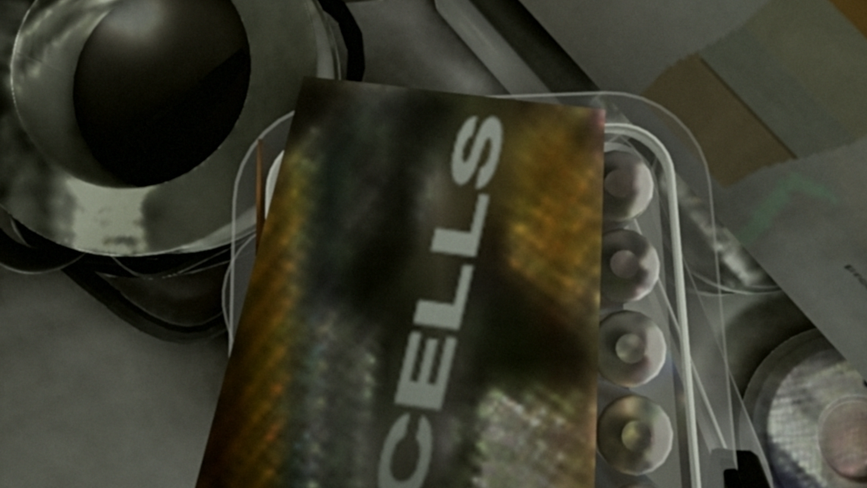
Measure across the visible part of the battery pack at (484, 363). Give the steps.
Physical size ≈ 6.8 cm
Endpoints: (229, 350), (728, 376)
Size in pixels = sqrt((728 - 229)^2 + (376 - 350)^2) = 500 px
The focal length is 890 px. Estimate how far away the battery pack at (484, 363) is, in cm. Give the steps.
Distance from the camera = focal length * physical size / size in pixels = 890 * 6.8 / 500 = 12.1 cm
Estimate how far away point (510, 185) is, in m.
0.118
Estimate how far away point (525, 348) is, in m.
0.114
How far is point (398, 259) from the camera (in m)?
0.116
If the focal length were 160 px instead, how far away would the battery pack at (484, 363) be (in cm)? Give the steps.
Distance from the camera = focal length * physical size / size in pixels = 160 * 6.8 / 500 = 2.2 cm
